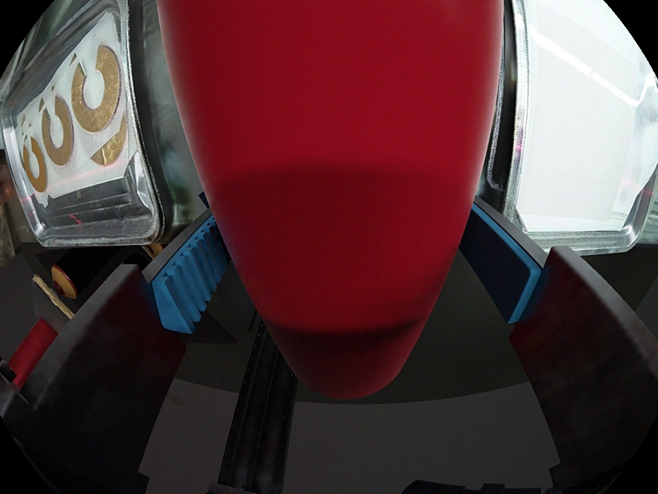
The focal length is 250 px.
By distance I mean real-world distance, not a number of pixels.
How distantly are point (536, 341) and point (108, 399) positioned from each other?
0.08 meters

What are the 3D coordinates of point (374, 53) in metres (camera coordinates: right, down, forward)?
(0.005, -0.022, 0.022)

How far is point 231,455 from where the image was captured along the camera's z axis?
0.41 metres

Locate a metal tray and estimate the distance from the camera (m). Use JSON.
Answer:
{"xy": [88, 214], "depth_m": 0.211}

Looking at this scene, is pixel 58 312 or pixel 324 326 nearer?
pixel 324 326

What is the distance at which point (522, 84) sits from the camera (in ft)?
0.37

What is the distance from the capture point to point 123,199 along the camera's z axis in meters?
0.20

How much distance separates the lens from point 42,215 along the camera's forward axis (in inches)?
8.46

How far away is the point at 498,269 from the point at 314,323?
0.05 meters

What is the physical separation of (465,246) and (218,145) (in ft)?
0.23

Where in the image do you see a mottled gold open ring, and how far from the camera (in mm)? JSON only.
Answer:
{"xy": [97, 119], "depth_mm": 146}

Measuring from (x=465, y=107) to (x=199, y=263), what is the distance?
0.07 m

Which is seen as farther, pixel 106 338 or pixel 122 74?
pixel 122 74

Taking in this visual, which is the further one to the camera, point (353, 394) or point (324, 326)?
point (353, 394)

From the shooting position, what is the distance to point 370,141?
30 mm

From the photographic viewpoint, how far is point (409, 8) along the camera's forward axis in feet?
0.06

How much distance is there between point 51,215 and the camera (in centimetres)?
21.5

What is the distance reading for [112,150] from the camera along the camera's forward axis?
0.17 metres

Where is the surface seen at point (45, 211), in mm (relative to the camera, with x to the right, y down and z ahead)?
(-434, -55, 211)
